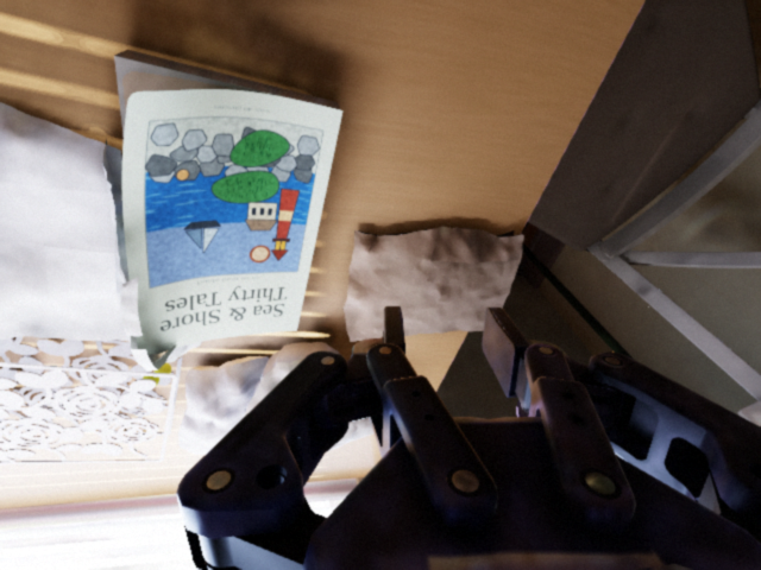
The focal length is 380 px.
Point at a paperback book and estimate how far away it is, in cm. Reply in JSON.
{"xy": [212, 157], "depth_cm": 22.1}
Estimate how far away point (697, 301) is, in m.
0.844
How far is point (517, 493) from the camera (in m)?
0.075
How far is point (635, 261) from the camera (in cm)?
68.1
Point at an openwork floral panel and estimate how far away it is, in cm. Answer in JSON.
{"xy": [32, 419], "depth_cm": 33.1}
